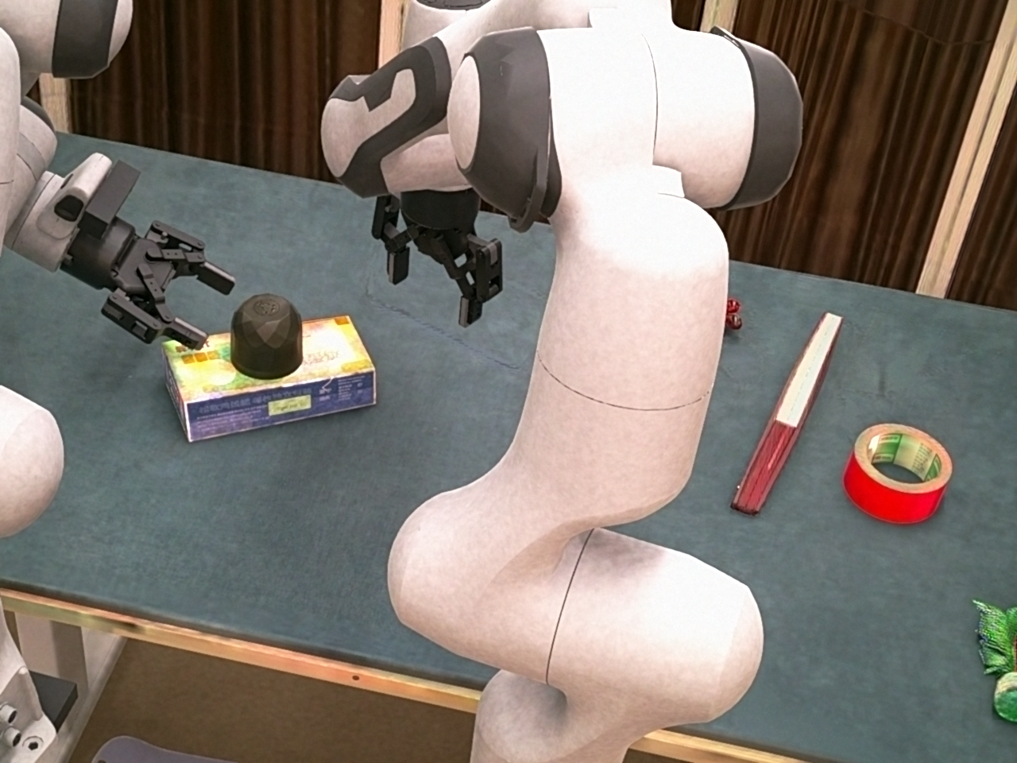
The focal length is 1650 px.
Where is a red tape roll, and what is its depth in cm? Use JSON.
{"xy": [908, 449], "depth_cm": 173.6}
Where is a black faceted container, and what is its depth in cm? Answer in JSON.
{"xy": [279, 356], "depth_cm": 167.1}
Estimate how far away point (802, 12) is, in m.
2.259
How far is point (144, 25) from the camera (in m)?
2.269
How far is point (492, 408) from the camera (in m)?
1.761
